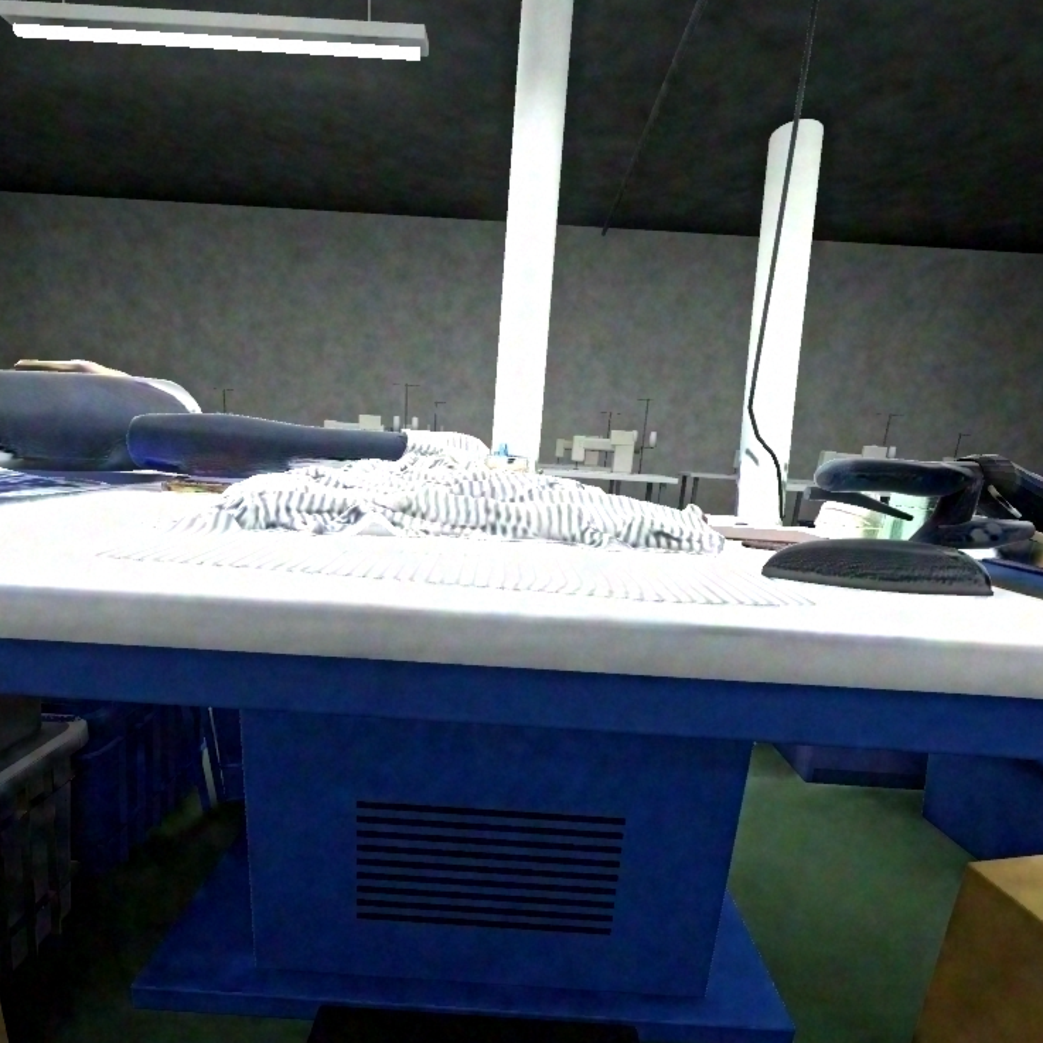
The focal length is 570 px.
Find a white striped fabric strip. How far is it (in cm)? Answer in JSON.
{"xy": [655, 580], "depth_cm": 52.0}
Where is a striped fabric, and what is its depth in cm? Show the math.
Position in the image: (515, 524)
Edges: (219, 499), (707, 524)
Span in the image = √((707 − 219)² + (524 − 499)²) = 489 px
Physical span ≈ 61.0 cm
Distance = focal length × physical span ÷ span in the image = 570 × 61.0 ÷ 489 = 71.1 cm
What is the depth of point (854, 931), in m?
1.156
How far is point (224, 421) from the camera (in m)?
1.028
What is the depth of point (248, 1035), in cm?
88.7
